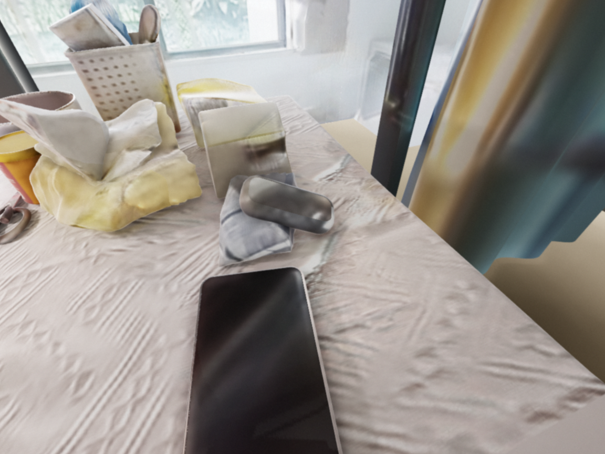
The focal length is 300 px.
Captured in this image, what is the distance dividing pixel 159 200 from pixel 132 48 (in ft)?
0.657

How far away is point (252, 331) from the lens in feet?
0.633

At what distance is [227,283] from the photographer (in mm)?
221

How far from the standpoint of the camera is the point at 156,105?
0.337 m

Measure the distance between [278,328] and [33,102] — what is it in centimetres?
45.6

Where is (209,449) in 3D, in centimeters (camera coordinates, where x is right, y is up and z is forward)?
(-4.6, -10.9, 14.6)

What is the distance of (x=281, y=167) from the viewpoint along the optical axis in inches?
12.21

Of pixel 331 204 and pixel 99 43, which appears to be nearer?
pixel 331 204

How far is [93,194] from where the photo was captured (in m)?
0.259

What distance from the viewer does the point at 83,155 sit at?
0.239 m

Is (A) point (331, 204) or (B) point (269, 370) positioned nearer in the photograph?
(B) point (269, 370)

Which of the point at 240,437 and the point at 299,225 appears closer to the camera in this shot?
the point at 240,437

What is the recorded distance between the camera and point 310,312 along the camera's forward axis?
20.4 centimetres

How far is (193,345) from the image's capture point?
0.188 metres

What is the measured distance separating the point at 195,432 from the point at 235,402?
0.076 ft

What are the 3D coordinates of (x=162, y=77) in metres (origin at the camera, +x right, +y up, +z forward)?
(-0.178, 0.188, 0.371)

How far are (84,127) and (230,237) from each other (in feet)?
0.486
